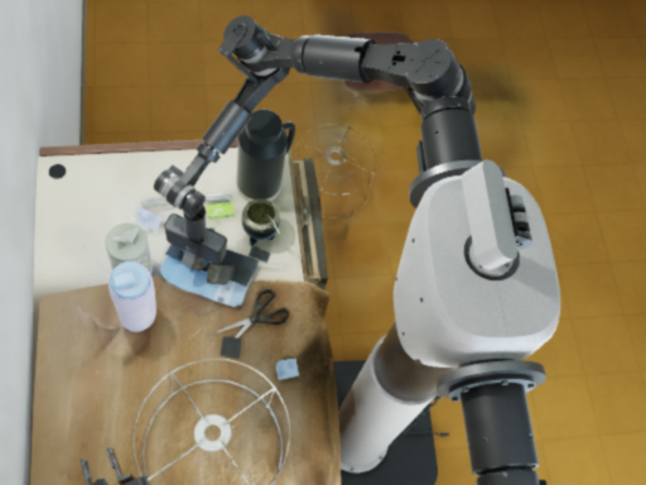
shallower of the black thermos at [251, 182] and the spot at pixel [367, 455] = The black thermos at [251, 182]
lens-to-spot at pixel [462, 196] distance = 1.3 metres
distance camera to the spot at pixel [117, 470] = 1.5 metres
